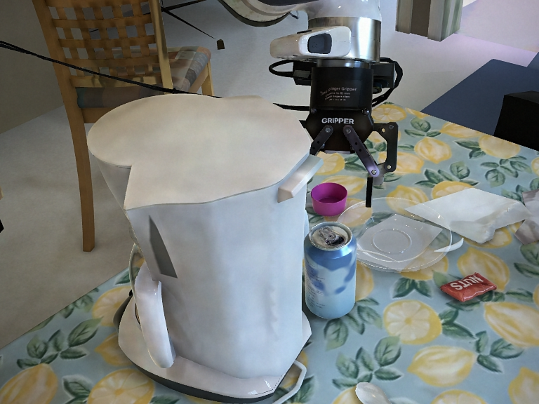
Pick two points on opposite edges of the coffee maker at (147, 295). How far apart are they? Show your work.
Actual span ≈ 2.9 cm
Endpoints: (134, 298), (161, 292)
Span in the image = √((161 - 134)² + (298 - 292)²) = 28 px
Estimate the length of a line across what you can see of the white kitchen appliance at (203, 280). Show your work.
Actual span ≈ 34.5 cm
Endpoints: (202, 398), (206, 95)
Span in the image = √((206 - 202)² + (398 - 95)²) = 303 px
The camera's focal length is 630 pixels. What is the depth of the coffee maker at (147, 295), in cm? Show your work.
Distance = focal length · actual span / span in the image = 630 · 2.9 / 28 = 65.2 cm
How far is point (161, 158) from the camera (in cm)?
59.0
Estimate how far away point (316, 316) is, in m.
0.84
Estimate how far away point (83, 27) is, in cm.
188.2
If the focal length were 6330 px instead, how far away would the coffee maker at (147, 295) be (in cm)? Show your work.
Distance = focal length · actual span / span in the image = 6330 · 2.9 / 28 = 655.6 cm
